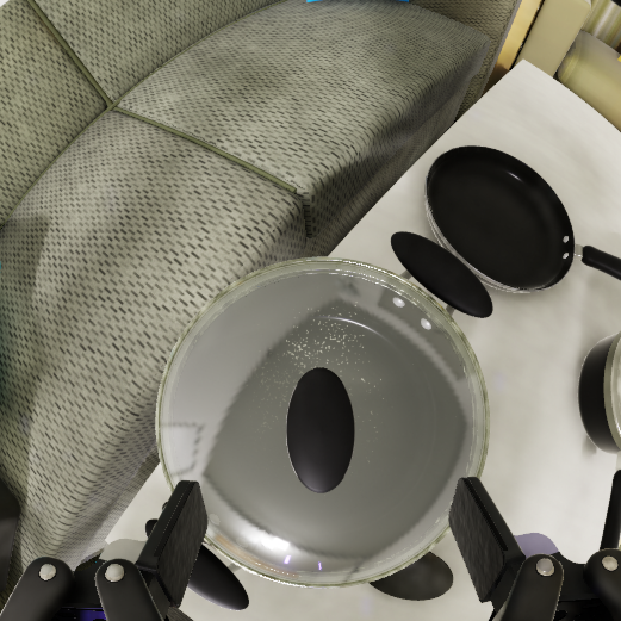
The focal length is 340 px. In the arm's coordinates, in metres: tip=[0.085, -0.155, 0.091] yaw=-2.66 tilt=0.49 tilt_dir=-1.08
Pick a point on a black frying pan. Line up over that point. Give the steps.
Black frying pan: pixel (495, 207)
Where the gripper would land: (327, 465)
Error right in the image: about 0.217 m
Error up in the image: about 0.268 m
Image right, in the arm's axes = (cos(yaw), sin(yaw)) = (cos(-2.66), sin(-2.66)) = (-0.886, -0.463)
Image up, in the arm's axes = (-sin(yaw), cos(yaw)) = (0.463, -0.886)
Move = error right * image right + error up * image up = 0.217 * (-0.886, -0.463) + 0.268 * (0.463, -0.886) = (-0.068, -0.338) m
New position = tip + move = (0.085, -0.155) + (-0.068, -0.338) = (0.017, -0.493) m
Length of the move = sqrt((-0.068)^2 + (-0.338)^2) = 0.345 m
Lined up to begin with (within 0.02 m)? 0.345 >= 0.02, so no
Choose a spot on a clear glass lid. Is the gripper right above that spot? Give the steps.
Clear glass lid: pixel (320, 418)
Where the gripper would land: (327, 465)
Error right in the image: about -0.003 m
Error up in the image: about 0.023 m
Image right, in the arm's axes = (cos(yaw), sin(yaw)) = (cos(-2.66), sin(-2.66)) = (-0.886, -0.463)
Image up, in the arm's axes = (-sin(yaw), cos(yaw)) = (0.463, -0.886)
Move = error right * image right + error up * image up = -0.003 * (-0.886, -0.463) + 0.023 * (0.463, -0.886) = (0.013, -0.019) m
New position = tip + move = (0.085, -0.155) + (0.013, -0.019) = (0.098, -0.174) m
Length of the move = sqrt(0.013^2 + (-0.019)^2) = 0.023 m
Lined up (within 0.02 m)? 0.023 >= 0.02, so no
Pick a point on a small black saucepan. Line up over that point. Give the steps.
Small black saucepan: pixel (598, 358)
Where the gripper would land: (327, 465)
Error right in the image: about 0.303 m
Error up in the image: about 0.068 m
Image right, in the arm's axes = (cos(yaw), sin(yaw)) = (cos(-2.66), sin(-2.66)) = (-0.886, -0.463)
Image up, in the arm's axes = (-sin(yaw), cos(yaw)) = (0.463, -0.886)
Move = error right * image right + error up * image up = 0.303 * (-0.886, -0.463) + 0.068 * (0.463, -0.886) = (-0.237, -0.201) m
New position = tip + move = (0.085, -0.155) + (-0.237, -0.201) = (-0.152, -0.356) m
Length of the move = sqrt((-0.237)^2 + (-0.201)^2) = 0.311 m
Lined up to begin with (within 0.02 m)? 0.311 >= 0.02, so no
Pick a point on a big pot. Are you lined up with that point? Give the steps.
Big pot: pixel (411, 247)
Where the gripper would land: (327, 465)
Error right in the image: about 0.066 m
Error up in the image: about 0.146 m
Image right, in the arm's axes = (cos(yaw), sin(yaw)) = (cos(-2.66), sin(-2.66)) = (-0.886, -0.463)
Image up, in the arm's axes = (-sin(yaw), cos(yaw)) = (0.463, -0.886)
Move = error right * image right + error up * image up = 0.066 * (-0.886, -0.463) + 0.146 * (0.463, -0.886) = (0.009, -0.160) m
New position = tip + move = (0.085, -0.155) + (0.009, -0.160) = (0.094, -0.315) m
Length of the move = sqrt(0.009^2 + (-0.160)^2) = 0.160 m
Lined up (within 0.02 m)? 0.160 >= 0.02, so no
